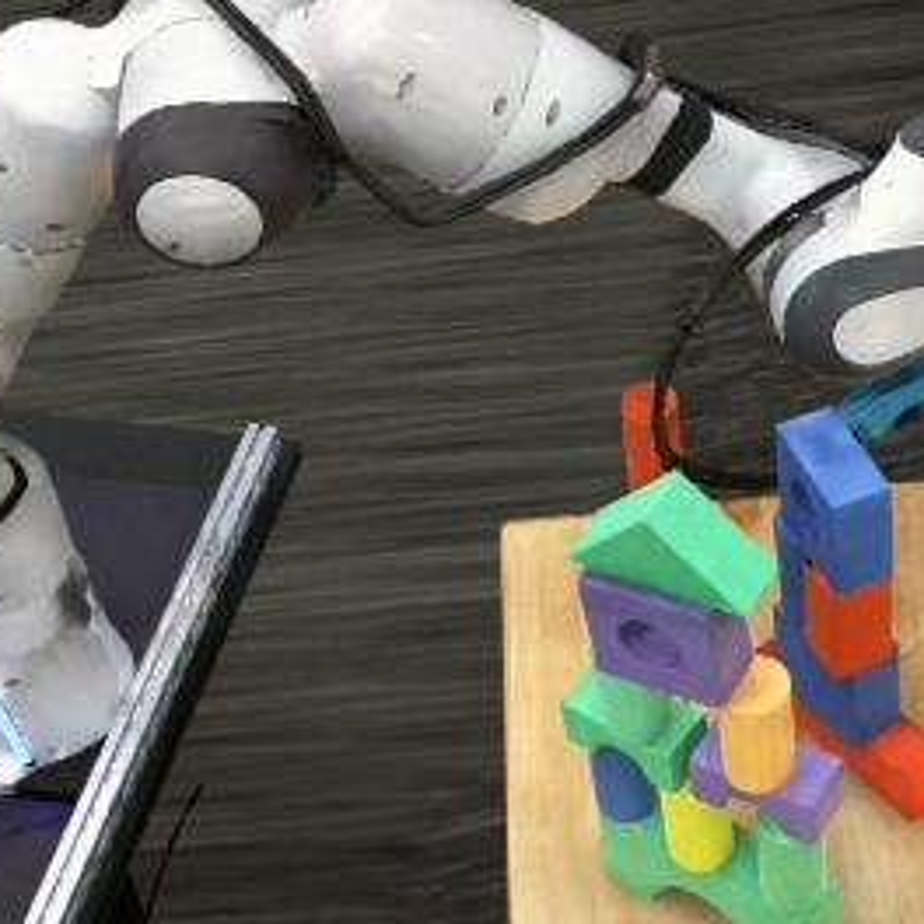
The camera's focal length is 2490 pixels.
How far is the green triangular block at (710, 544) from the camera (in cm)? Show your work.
Real span ≈ 9.7 cm
Opposite edges: (602, 508), (780, 567)
Span in the image = √((780 − 602)² + (567 − 508)²) = 188 px
Distance from the camera = focal length × real span ÷ span in the image = 2490 × 9.7 ÷ 188 = 128.5 cm
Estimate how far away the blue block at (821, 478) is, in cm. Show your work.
Real span ≈ 10.6 cm
Opposite edges: (784, 423), (886, 577)
Span in the image = √((886 − 784)² + (577 − 423)²) = 185 px
Distance from the camera = focal length × real span ÷ span in the image = 2490 × 10.6 ÷ 185 = 142.7 cm
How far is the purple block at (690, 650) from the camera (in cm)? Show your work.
Real span ≈ 9.1 cm
Opposite edges: (584, 616), (748, 669)
Span in the image = √((748 − 584)² + (669 − 616)²) = 172 px
Distance from the camera = focal length × real span ÷ span in the image = 2490 × 9.1 ÷ 172 = 131.7 cm
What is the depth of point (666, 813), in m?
1.427
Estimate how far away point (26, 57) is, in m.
1.383
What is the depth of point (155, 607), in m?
1.921
